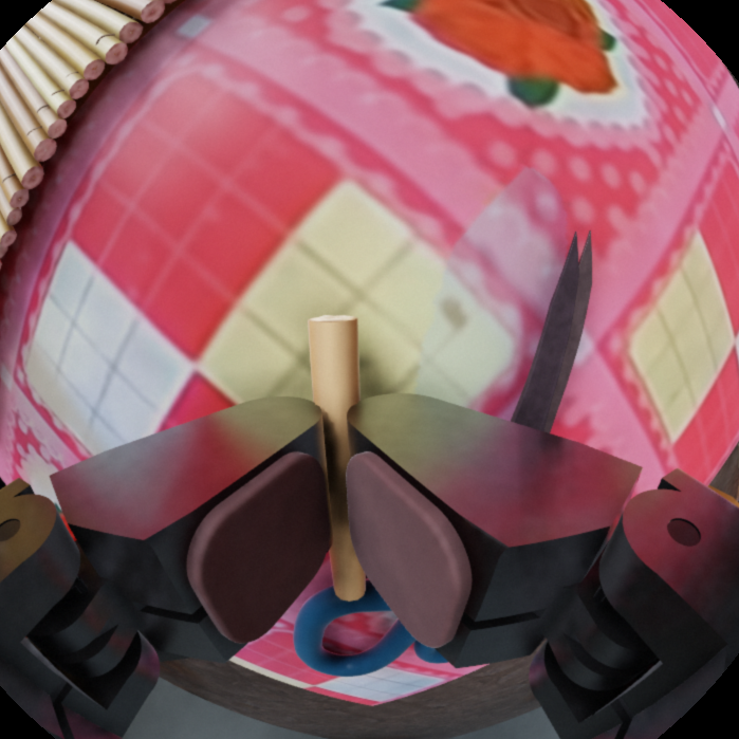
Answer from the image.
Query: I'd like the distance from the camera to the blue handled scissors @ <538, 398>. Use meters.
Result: 0.075m
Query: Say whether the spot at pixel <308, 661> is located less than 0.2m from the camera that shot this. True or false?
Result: true
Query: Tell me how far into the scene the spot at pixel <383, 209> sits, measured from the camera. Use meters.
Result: 0.069m
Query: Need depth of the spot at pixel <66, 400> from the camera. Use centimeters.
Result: 7.9cm
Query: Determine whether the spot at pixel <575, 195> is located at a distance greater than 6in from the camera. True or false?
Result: false
